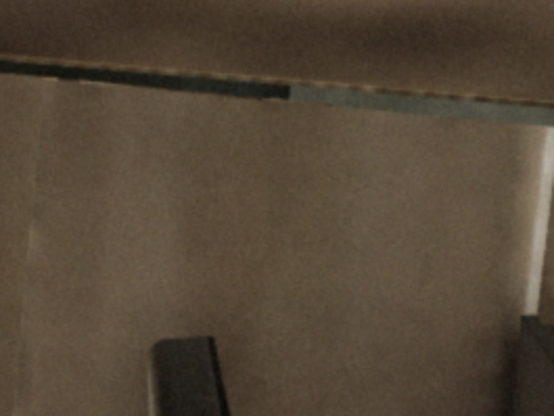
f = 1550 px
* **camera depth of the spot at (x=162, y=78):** 54 inches
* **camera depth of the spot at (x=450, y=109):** 63 inches
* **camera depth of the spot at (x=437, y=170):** 7 inches
